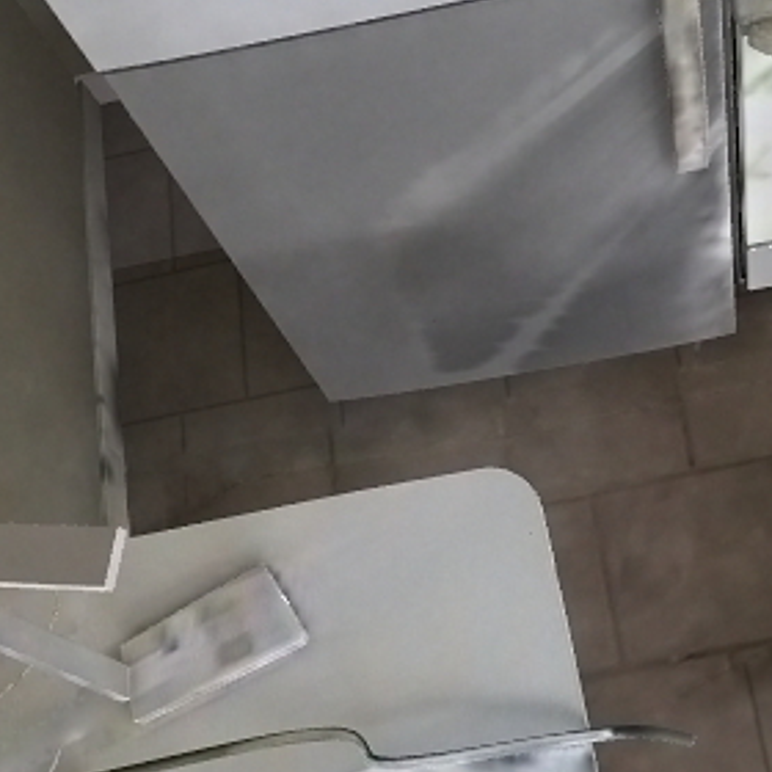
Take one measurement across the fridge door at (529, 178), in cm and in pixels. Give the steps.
Physical size: about 70.8 cm
Edges: (221, 243), (727, 137)
Size in pixels = sqrt((727 - 221)^2 + (243 - 137)^2) = 517 px
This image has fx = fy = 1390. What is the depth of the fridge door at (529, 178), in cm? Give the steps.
Depth = focal length * physical size / size in pixels = 1390 * 70.8 / 517 = 190.4 cm
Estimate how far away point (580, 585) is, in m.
2.319
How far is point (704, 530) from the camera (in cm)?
231.3
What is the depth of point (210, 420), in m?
2.582
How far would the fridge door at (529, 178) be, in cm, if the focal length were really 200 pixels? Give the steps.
Depth = focal length * physical size / size in pixels = 200 * 70.8 / 517 = 27.4 cm
